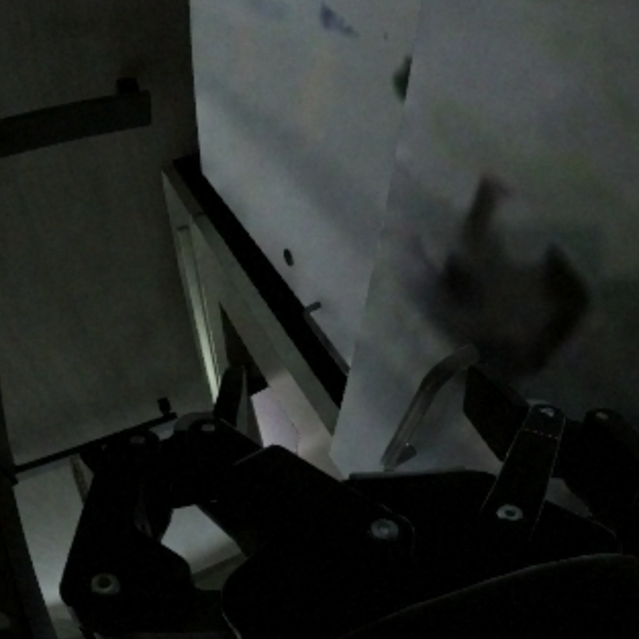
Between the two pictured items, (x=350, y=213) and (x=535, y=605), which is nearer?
(x=535, y=605)

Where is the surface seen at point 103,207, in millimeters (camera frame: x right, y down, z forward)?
(-426, -224, 788)

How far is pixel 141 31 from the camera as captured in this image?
0.590 m

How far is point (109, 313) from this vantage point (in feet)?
3.223

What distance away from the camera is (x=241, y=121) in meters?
0.504

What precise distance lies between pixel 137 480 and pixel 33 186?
2.639 feet

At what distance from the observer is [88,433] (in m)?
1.252

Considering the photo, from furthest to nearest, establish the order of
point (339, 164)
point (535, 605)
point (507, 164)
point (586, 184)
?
point (339, 164) → point (507, 164) → point (586, 184) → point (535, 605)

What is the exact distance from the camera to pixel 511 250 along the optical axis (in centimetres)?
14.8

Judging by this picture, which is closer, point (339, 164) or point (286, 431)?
point (339, 164)

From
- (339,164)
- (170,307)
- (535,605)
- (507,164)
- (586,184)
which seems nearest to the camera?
(535,605)

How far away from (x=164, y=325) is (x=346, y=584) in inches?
44.39

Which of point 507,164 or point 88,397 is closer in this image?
point 507,164

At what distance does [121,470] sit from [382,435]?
0.233m

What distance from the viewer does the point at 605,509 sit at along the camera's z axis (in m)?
0.102

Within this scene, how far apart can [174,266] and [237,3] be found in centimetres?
69.4

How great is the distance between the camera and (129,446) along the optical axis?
0.100m

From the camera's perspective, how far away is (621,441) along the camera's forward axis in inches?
4.02

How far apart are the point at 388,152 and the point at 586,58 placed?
0.706 feet

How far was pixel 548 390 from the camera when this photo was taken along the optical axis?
0.505 ft

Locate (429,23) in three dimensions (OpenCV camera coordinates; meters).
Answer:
(0.042, -0.107, 0.134)

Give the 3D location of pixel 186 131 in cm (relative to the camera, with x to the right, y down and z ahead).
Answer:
(-25.2, -36.4, 77.8)

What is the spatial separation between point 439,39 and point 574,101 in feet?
0.188
